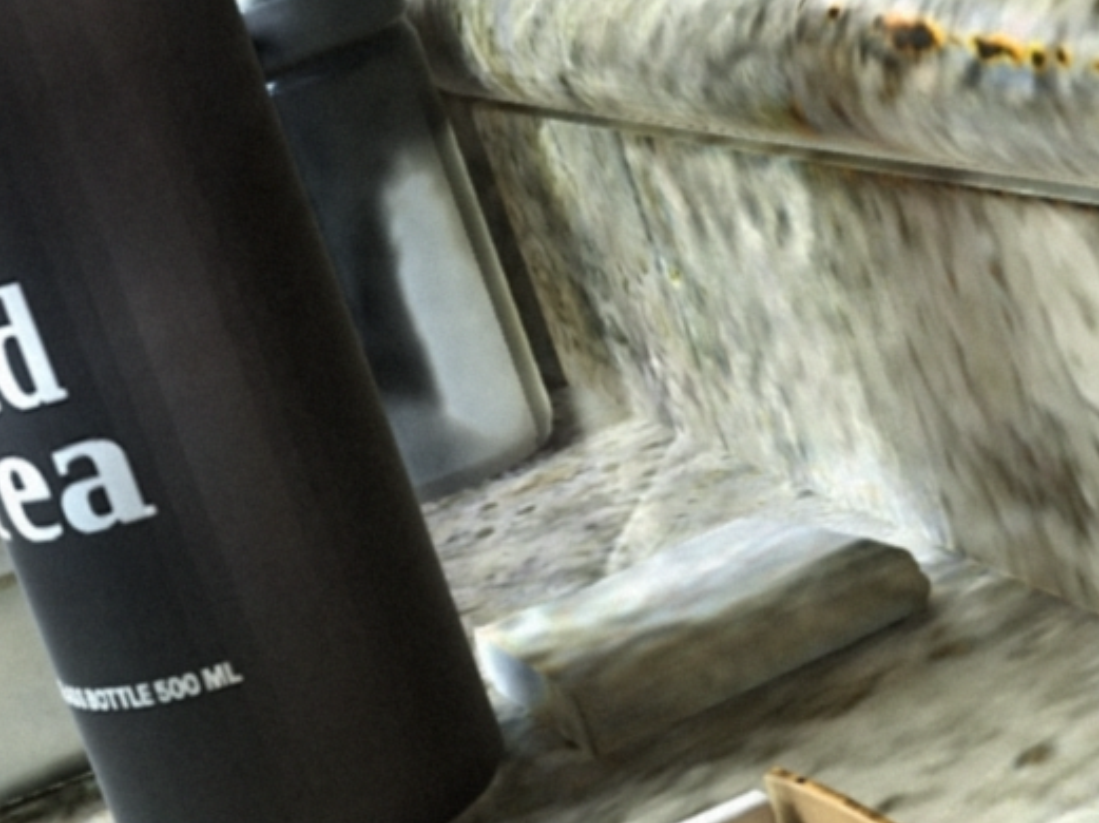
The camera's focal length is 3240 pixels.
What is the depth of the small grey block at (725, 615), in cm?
60.7
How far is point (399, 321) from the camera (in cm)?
77.5
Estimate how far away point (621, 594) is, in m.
0.62
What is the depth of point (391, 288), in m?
0.77
